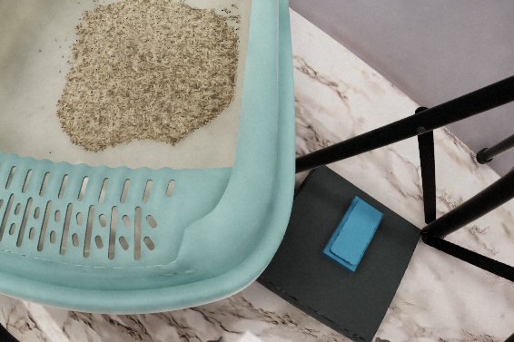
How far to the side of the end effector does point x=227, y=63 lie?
Left: 81 mm
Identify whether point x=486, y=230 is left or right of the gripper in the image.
Right
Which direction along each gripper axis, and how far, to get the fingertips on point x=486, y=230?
Right: 218 mm; down: 111 mm; forward: 233 mm
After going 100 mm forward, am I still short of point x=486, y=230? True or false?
True
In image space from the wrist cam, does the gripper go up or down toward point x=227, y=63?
Up
